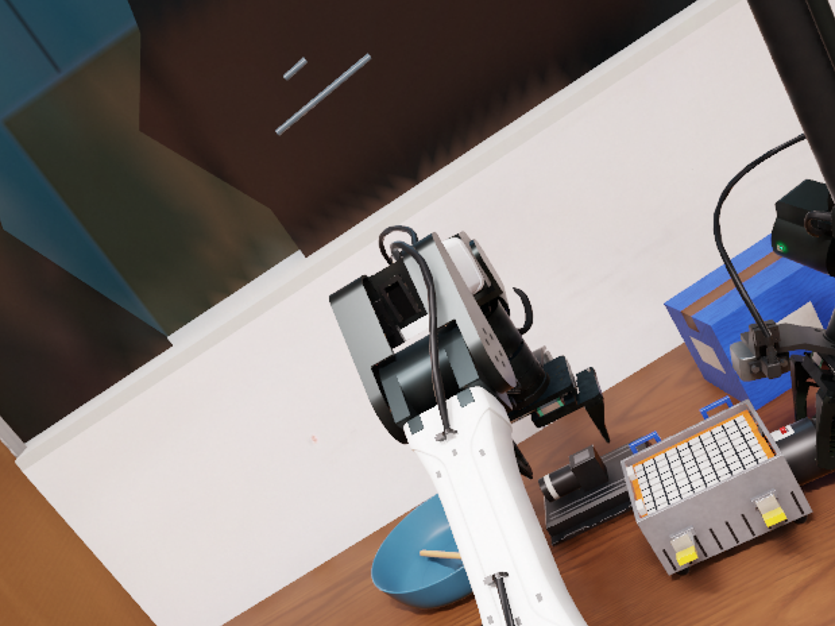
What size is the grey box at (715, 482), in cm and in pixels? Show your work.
Physical size ≈ 13.6 cm
Endpoints: (636, 522), (780, 451)
Size in pixels = sqrt((780 - 636)^2 + (522 - 451)^2) = 161 px
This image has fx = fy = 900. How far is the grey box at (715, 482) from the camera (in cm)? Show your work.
Depth = focal length * physical size / size in pixels = 900 * 13.6 / 161 = 76.0 cm
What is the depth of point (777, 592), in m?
0.745
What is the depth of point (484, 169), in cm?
113.4
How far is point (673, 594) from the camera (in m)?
0.816
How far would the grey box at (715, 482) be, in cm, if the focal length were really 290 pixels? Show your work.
Depth = focal length * physical size / size in pixels = 290 * 13.6 / 161 = 24.5 cm
